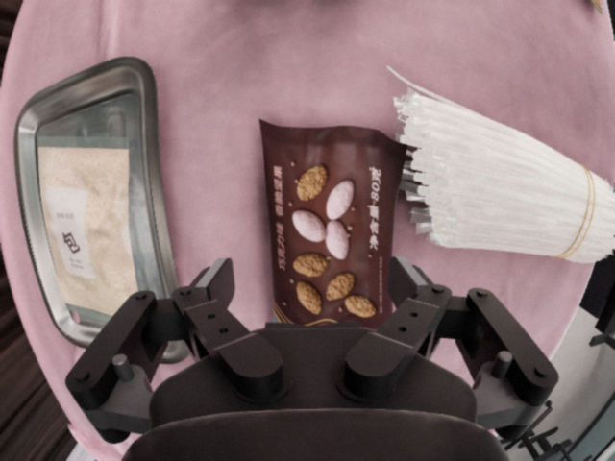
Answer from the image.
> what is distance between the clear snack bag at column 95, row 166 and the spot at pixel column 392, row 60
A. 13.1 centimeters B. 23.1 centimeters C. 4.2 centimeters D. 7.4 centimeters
B. 23.1 centimeters
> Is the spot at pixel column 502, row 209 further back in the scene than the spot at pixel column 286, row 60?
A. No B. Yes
A. No
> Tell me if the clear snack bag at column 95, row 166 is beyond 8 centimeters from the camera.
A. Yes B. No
A. Yes
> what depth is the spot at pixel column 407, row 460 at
2.0 centimeters
